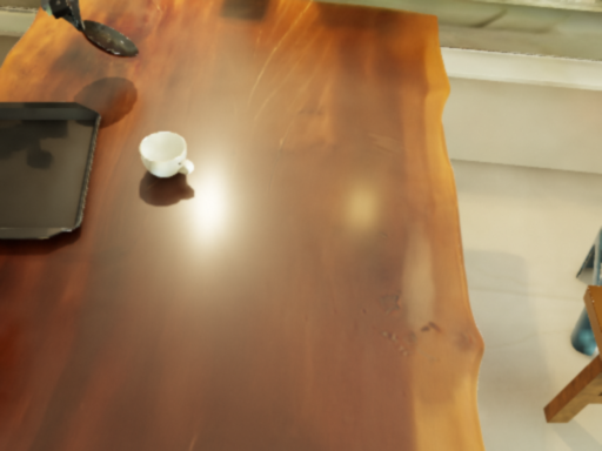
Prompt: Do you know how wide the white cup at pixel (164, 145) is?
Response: Approximately 0.3 ft.

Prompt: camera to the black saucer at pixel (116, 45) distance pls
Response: Approximately 7.4 ft.

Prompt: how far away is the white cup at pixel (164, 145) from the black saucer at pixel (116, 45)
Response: Approximately 1.1 ft.

